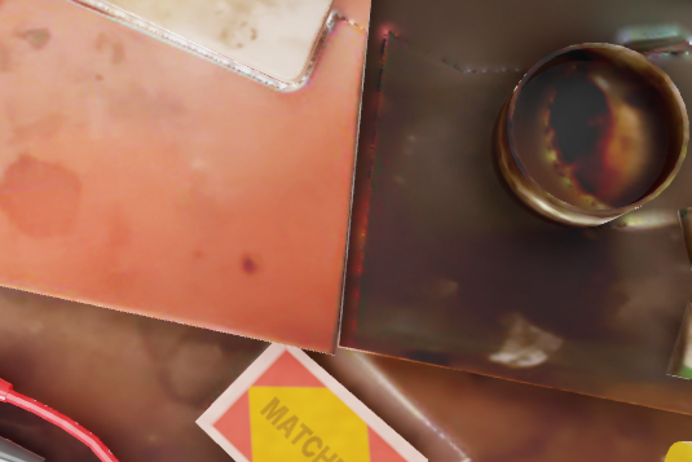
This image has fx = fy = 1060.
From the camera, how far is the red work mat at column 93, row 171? approximately 28.8 centimeters
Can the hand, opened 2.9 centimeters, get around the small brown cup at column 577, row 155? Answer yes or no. no
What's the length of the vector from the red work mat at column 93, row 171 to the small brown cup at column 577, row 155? approximately 12.4 centimeters
